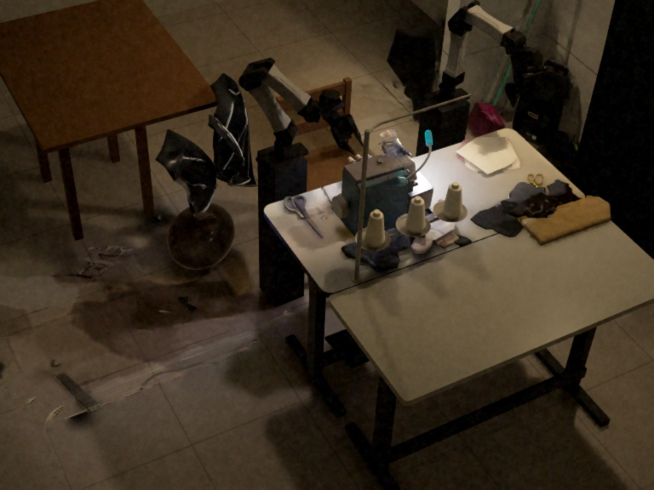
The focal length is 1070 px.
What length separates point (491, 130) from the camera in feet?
17.344

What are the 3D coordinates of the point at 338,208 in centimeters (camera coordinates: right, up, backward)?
(4.0, 12.6, -370.4)

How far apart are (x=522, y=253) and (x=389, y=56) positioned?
1905mm

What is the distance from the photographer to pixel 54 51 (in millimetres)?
4452

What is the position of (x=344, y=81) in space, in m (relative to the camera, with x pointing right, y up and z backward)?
(0.072, 0.674, -4.380)

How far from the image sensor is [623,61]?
4511 millimetres

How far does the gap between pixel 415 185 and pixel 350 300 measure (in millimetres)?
512

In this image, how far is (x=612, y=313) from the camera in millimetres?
3500

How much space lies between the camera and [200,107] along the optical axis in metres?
4.209

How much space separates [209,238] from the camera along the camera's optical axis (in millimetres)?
4498

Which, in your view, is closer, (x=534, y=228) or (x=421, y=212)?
(x=421, y=212)

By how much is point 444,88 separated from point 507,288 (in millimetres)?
1063

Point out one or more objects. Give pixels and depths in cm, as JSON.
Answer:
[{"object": "white fabric", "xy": [490, 160], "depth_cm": 404.0}, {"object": "tan cloth", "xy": [596, 212], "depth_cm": 384.1}]

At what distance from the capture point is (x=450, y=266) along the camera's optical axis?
3.637 m

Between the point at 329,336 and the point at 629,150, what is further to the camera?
the point at 629,150

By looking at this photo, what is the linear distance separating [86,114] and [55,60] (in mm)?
411

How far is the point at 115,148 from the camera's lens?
5114 mm
